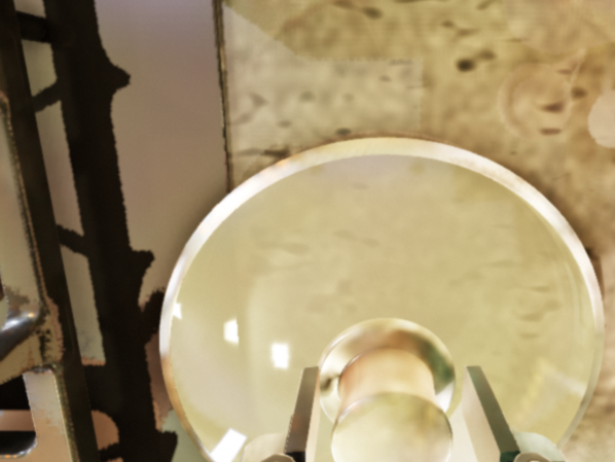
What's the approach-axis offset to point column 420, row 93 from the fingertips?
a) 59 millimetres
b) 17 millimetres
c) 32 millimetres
c
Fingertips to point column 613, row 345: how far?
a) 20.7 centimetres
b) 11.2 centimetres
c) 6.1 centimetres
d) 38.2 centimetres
b
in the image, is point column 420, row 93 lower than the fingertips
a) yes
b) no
b
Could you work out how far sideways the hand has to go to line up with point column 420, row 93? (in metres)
right: 0.012 metres
